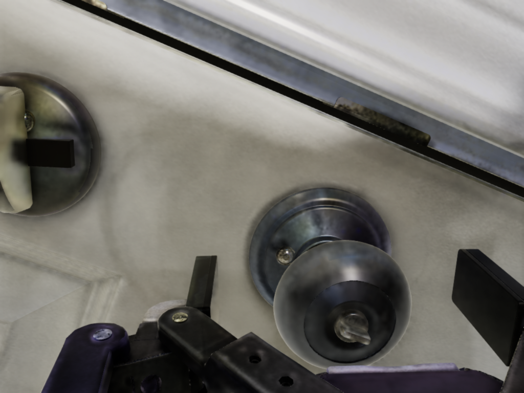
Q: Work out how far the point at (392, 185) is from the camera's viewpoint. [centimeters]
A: The camera is 21 cm from the point at (392, 185).
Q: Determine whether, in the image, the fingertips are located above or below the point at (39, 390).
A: In the image, the fingertips are above the point at (39, 390).
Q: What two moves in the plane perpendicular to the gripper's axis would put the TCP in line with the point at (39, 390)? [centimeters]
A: The alignment correction needed for the point at (39, 390) in the gripper's frame is 14 cm left and 9 cm down.
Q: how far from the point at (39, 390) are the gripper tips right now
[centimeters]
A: It measures 18 cm.
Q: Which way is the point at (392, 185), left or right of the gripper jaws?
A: Right, judging by the image.
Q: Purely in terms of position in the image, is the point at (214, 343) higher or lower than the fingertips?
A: The point at (214, 343) is lower in the image.
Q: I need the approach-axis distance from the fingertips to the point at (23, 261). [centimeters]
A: 5 cm ahead.
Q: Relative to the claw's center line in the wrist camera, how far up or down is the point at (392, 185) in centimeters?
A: A correction of 2 cm up.
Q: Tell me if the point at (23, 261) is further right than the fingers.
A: no
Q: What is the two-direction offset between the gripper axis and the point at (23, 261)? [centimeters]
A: The alignment correction needed for the point at (23, 261) in the gripper's frame is 14 cm left and 2 cm down.
